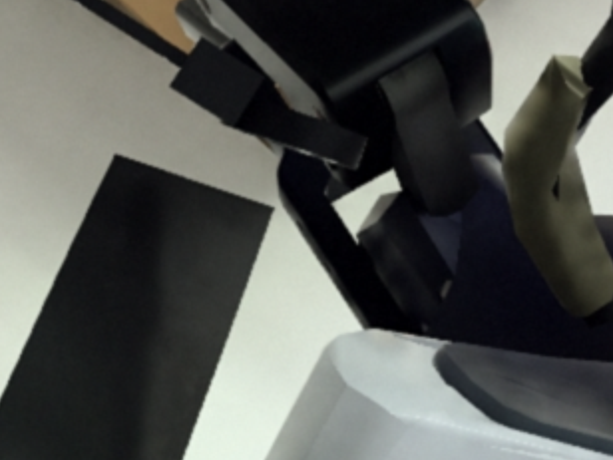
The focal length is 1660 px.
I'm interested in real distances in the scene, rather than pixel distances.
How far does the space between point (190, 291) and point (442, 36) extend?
0.285m

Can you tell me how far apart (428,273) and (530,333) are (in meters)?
0.028

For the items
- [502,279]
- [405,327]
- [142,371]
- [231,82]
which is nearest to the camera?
[231,82]

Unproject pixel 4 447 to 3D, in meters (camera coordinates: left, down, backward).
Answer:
(0.091, 0.065, -0.499)

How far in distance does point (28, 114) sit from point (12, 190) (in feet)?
0.081

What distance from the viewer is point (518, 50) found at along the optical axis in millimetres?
534

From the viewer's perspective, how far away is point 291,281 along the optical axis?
0.514 m

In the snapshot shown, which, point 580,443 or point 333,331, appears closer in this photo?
point 580,443

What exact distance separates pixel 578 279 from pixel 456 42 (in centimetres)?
5.9

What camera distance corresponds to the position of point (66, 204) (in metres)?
0.516

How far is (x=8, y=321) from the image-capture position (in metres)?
0.507

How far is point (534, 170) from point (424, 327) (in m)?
0.090

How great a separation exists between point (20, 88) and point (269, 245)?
93 millimetres

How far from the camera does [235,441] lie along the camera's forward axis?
0.502m

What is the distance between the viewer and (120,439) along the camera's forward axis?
1.643 feet

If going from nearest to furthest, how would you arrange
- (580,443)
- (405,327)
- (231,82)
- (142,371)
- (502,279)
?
1. (231,82)
2. (580,443)
3. (502,279)
4. (405,327)
5. (142,371)

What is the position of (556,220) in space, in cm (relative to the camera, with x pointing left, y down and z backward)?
(-2.8, -0.1, -18.3)

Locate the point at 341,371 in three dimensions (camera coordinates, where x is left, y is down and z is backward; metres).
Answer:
(-0.003, 0.013, -0.157)

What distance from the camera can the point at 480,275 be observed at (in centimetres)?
24.1

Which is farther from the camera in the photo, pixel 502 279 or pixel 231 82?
pixel 502 279

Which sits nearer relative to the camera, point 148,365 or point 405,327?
point 405,327

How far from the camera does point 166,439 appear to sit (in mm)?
501

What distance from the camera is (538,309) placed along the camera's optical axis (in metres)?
0.228
